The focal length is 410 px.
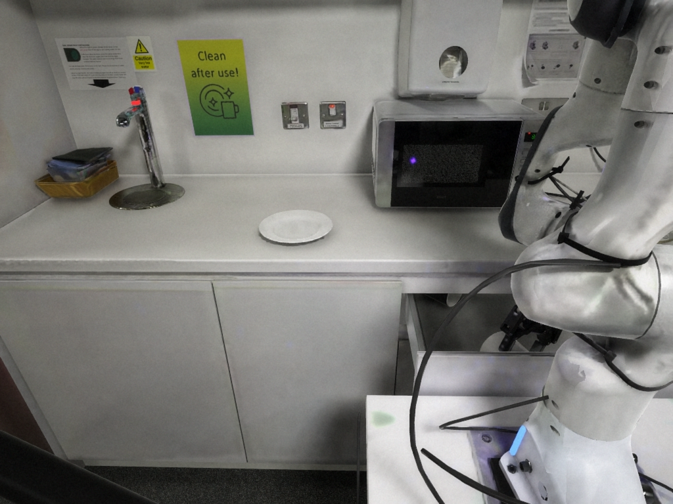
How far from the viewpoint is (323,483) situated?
140.9 centimetres

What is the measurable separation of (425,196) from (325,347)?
49.3 cm

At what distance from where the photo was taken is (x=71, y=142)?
4.597 feet

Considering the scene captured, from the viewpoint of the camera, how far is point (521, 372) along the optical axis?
2.540 feet

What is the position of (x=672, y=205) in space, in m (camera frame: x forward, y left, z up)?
(0.382, -0.310, 0.043)

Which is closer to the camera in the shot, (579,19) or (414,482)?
(579,19)

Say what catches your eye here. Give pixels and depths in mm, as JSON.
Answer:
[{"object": "brown basket", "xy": [68, 189], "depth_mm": 1219}, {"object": "white plate", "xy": [306, 223], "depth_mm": 1101}, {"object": "white cupboard door", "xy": [145, 344], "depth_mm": 1091}]

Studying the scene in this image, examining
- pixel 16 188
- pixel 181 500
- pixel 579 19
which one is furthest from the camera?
pixel 181 500

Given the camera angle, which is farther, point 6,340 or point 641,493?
point 6,340

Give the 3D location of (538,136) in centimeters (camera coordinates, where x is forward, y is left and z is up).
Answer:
(65.7, -32.0, 18.4)

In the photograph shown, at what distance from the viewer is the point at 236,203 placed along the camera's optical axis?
1.238m

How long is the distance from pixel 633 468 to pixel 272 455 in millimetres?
1040

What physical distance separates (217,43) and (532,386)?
48.94 inches

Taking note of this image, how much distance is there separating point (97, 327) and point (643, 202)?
3.787 feet

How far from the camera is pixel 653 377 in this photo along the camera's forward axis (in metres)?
0.459

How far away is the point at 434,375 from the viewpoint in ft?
2.574

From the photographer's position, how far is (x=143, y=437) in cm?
128.5

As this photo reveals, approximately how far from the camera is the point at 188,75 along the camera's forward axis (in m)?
1.301
